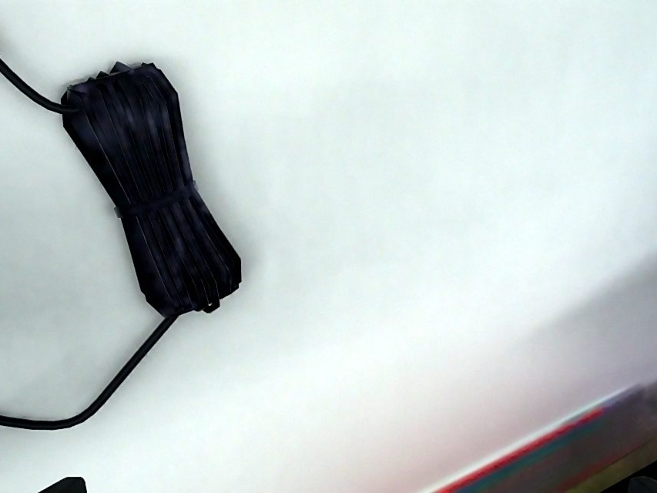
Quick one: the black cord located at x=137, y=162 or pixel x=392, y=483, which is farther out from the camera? The more distant is pixel x=392, y=483.
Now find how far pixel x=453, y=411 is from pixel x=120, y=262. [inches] About 6.0 in.
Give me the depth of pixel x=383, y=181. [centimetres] It's about 23.4 cm away.
